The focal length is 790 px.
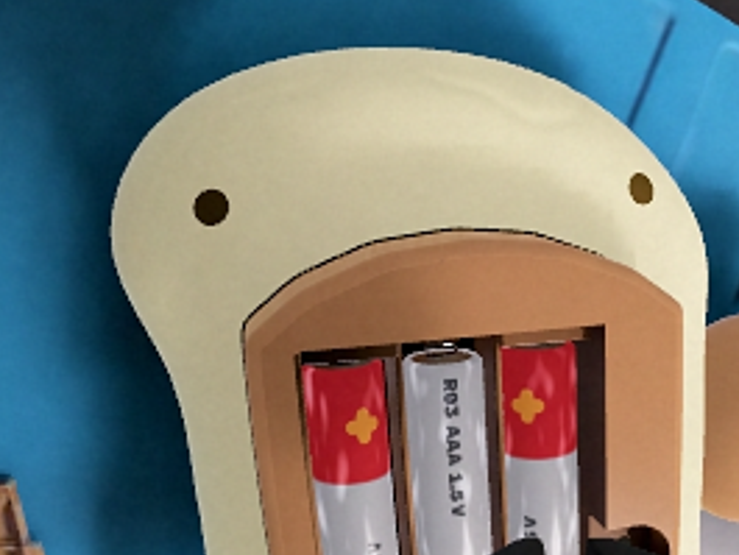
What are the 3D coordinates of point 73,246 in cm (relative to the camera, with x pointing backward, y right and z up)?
(-13.2, -5.2, 0.5)

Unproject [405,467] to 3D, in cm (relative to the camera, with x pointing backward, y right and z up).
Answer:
(-9.7, 0.4, -2.4)

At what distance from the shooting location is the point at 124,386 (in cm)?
13.5

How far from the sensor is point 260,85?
0.334 ft

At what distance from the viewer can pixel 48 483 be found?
135 mm

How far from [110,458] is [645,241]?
9.9cm

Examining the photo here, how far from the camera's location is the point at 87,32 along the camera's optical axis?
5.05 inches

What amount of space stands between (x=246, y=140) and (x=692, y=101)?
90mm

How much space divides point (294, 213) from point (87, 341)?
0.057 metres

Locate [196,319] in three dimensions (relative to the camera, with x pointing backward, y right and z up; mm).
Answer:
(-100, -22, -5)

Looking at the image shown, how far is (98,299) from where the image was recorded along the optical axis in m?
0.133

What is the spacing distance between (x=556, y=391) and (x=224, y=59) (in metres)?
0.079

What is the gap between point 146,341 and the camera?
13.5cm

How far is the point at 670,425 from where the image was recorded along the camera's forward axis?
0.095 meters

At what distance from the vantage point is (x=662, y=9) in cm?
13.9

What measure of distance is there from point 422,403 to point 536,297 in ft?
0.064

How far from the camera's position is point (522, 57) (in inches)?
5.41
